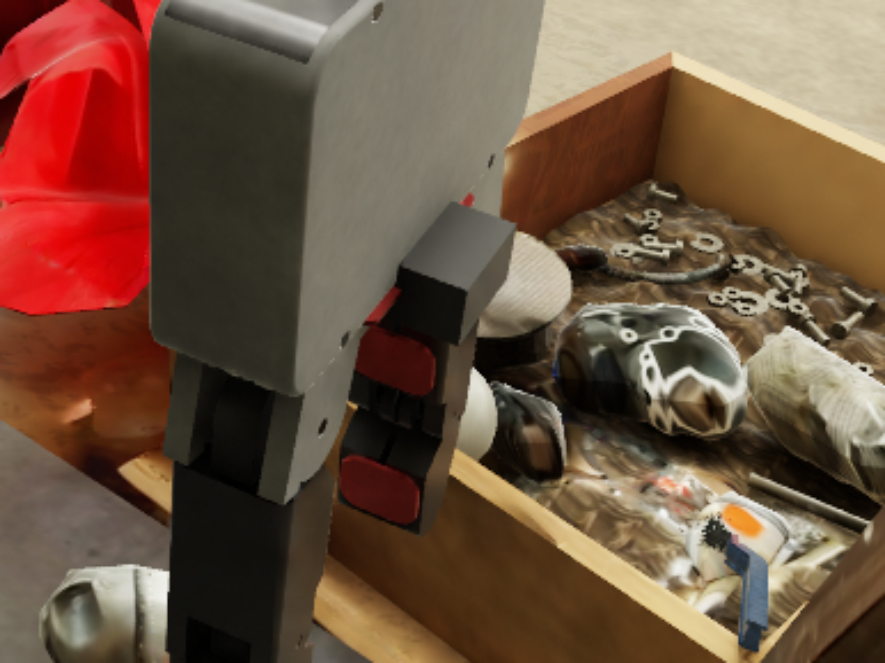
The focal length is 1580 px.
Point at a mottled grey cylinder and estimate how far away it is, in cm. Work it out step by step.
Location: (863, 411)
Opposite edges: (805, 460), (860, 371)
Apparent size = √((860 − 805)² + (460 − 371)²) = 105 px
Actual size ≈ 5.5 cm
Depth = focal length × actual size ÷ apparent size = 1580 × 5.5 ÷ 105 = 82.8 cm
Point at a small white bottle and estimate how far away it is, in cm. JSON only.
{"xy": [750, 533], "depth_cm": 76.5}
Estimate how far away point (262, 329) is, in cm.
41.7
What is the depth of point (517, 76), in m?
0.53
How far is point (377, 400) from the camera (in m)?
0.64
